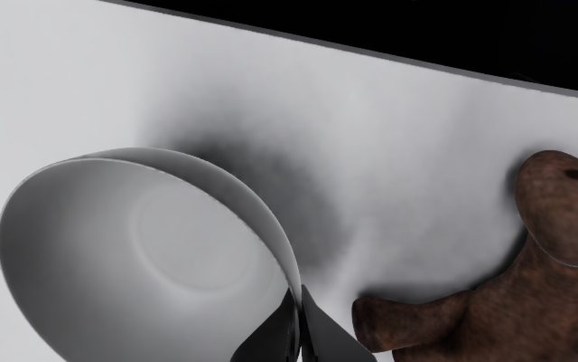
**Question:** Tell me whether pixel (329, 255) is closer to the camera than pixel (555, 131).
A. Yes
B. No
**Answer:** B

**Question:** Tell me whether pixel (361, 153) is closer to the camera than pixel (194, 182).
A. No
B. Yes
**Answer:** A

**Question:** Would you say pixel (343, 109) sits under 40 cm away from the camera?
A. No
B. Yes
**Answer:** B

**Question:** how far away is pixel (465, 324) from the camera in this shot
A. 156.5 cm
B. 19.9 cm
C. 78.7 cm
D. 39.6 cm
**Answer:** B

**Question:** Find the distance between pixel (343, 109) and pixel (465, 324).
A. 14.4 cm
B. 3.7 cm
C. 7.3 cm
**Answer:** A

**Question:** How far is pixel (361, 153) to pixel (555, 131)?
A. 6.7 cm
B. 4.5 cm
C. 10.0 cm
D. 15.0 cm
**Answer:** C

